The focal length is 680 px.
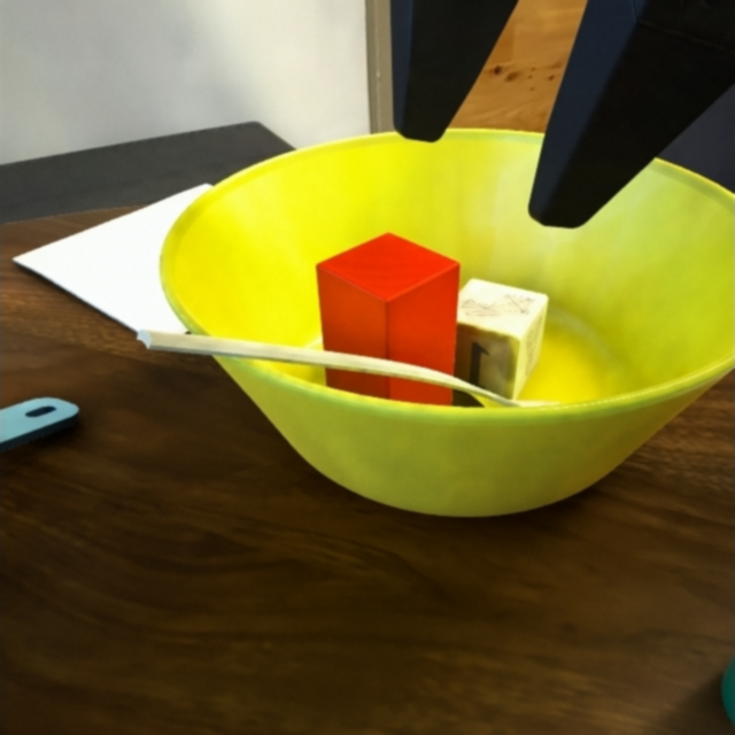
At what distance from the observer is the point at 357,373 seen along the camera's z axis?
198 mm

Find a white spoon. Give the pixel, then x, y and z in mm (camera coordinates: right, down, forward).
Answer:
(146, 335), at (-45, -6, 139)

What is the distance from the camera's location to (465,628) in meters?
0.169

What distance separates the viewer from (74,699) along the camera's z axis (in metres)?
0.158

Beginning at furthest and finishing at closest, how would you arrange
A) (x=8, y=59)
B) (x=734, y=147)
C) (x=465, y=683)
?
(x=734, y=147) > (x=8, y=59) > (x=465, y=683)

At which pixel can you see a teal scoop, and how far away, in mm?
(12, 427), 219 mm

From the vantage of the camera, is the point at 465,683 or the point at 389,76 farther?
the point at 389,76

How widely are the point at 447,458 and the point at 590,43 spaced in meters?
0.086

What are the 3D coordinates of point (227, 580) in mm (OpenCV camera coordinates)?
(-37, 57, 183)

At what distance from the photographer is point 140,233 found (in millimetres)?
354

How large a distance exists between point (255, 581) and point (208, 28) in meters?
1.507

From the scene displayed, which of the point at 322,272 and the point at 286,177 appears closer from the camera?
the point at 322,272

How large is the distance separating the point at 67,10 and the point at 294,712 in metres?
1.488

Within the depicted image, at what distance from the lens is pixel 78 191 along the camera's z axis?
1.193 m

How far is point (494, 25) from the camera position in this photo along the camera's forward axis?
149 millimetres

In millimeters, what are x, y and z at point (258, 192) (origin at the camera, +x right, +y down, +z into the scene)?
(-39, -63, 245)

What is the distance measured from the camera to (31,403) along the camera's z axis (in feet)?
0.779

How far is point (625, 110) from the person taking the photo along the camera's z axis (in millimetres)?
103

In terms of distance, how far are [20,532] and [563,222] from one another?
6.82 inches
